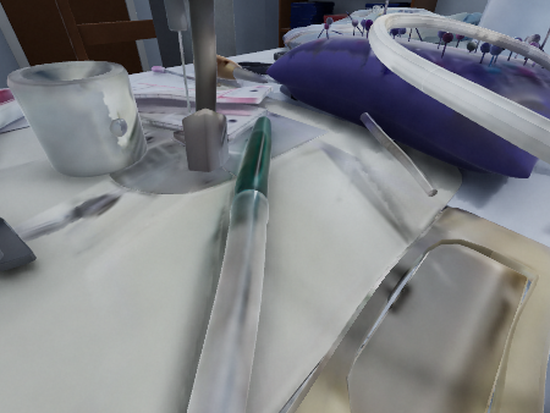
How far back from the lens is the point at (301, 264) (meters)? 0.071 metres.
Which one's further back, the grey cylinder @ (81, 144) or the white charging cable @ (549, 146)? The grey cylinder.
In terms of depth, which comes first from the camera: the point at (98, 170) or the point at (192, 20)? The point at (192, 20).
Checking: how far is the point at (460, 153) from my camera right now (meters)? 0.092 metres.
